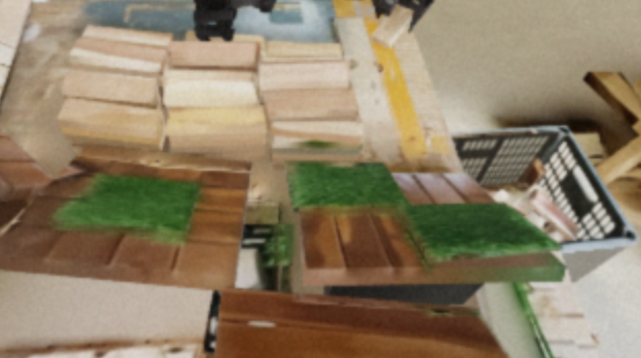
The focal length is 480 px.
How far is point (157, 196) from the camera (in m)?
0.647
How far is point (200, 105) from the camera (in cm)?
76.5
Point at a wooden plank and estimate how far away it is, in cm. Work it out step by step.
Position in the image: (238, 93)
Opposite edges: (164, 91), (255, 94)
Size in the image = sqrt((255 - 164)^2 + (94 - 91)^2) = 91 px
Real size: about 14.3 cm
Depth = focal length * real size / size in the image = 480 * 14.3 / 91 = 75.4 cm
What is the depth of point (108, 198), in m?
0.629
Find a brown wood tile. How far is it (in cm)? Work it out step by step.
Position in the image: (141, 229)
Opposite edges: (27, 205), (243, 226)
Size in the image = sqrt((243 - 27)^2 + (226 - 205)^2) = 217 px
Real size: about 26.9 cm
Depth = focal length * real size / size in the image = 480 * 26.9 / 217 = 59.5 cm
